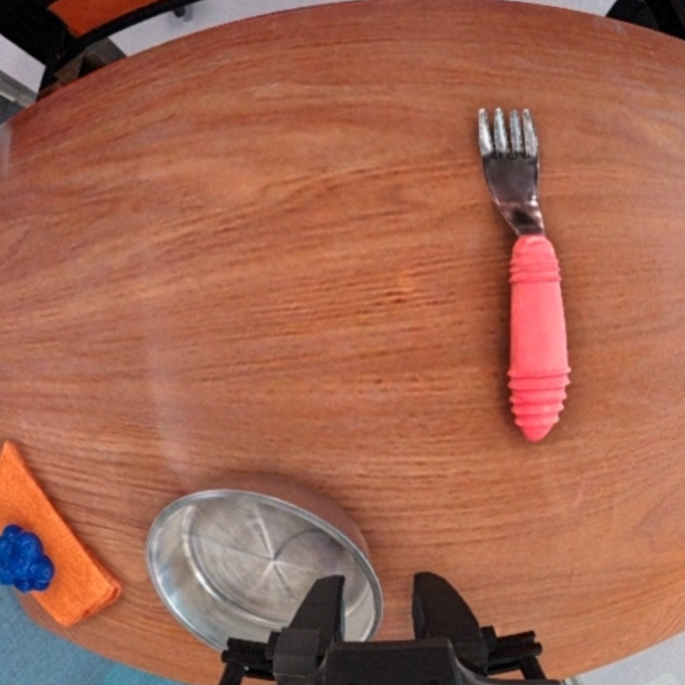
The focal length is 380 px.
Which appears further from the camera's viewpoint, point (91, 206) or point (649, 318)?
point (91, 206)

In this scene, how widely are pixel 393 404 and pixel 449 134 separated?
0.364 feet

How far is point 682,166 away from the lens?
0.122 m

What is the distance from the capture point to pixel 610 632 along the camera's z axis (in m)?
0.141

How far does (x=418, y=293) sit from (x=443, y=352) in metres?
0.025

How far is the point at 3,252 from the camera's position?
0.538 feet

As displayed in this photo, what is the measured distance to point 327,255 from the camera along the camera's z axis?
0.472 ft

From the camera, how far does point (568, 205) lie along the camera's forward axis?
13.2 cm

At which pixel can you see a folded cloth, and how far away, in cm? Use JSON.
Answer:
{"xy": [91, 593], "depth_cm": 16.1}

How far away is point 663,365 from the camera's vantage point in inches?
5.16

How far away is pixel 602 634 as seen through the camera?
0.465 feet

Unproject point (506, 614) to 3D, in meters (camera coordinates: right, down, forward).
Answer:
(0.079, 0.138, 0.147)

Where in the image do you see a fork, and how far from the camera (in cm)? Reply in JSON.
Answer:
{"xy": [532, 298], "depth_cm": 12.2}

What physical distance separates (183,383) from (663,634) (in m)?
0.331

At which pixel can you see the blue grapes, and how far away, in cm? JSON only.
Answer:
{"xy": [11, 563], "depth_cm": 14.0}

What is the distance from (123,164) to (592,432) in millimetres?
247

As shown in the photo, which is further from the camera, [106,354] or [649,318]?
[106,354]

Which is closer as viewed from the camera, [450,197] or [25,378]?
[450,197]

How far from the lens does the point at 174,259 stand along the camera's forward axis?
0.151 metres

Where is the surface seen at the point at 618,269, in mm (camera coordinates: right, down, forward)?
(117, -30, 131)
